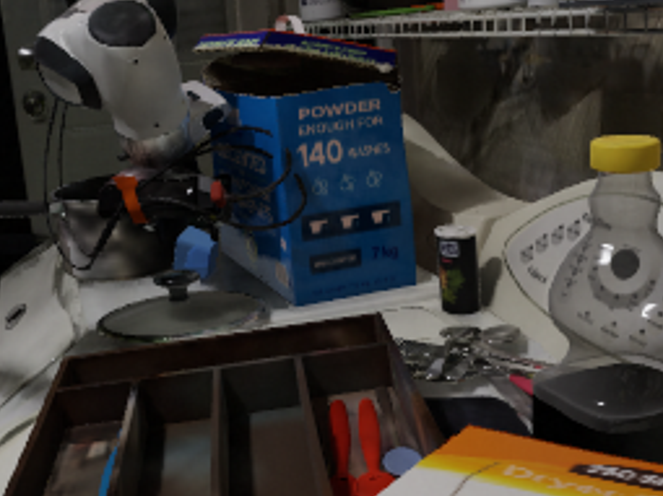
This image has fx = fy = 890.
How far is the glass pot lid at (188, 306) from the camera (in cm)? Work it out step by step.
Physical size ≈ 16.9 cm
Edges: (124, 306), (264, 306)
Size in pixels = 264 - 124 = 140 px
Distance = focal length · physical size / size in pixels = 890 · 16.9 / 140 = 107.4 cm
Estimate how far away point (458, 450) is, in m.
0.43
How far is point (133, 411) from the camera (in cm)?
68.3
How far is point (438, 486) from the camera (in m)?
0.40
